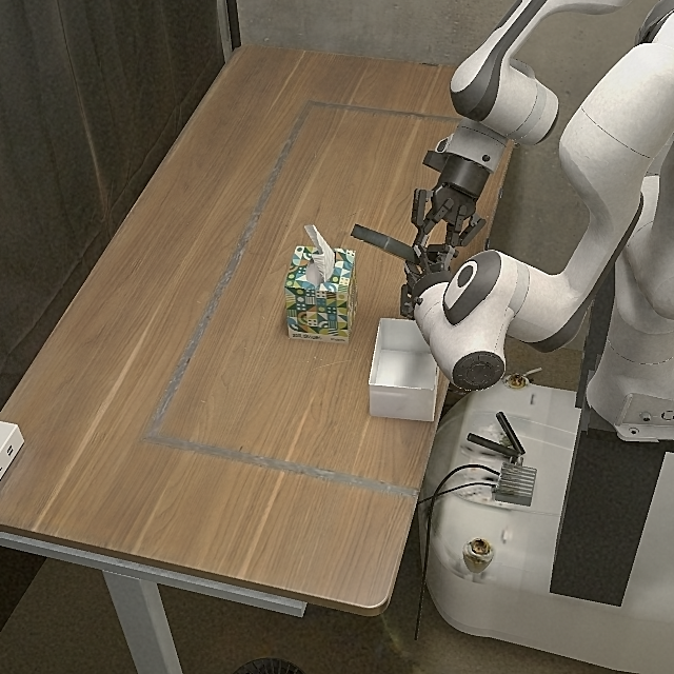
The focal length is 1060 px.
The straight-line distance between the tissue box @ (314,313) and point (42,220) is 0.52 m.
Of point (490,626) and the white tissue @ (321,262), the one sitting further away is point (490,626).
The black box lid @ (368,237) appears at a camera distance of 1.73 m.
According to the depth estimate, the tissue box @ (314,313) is 1.88 m from the camera.
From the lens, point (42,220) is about 1.90 m away.
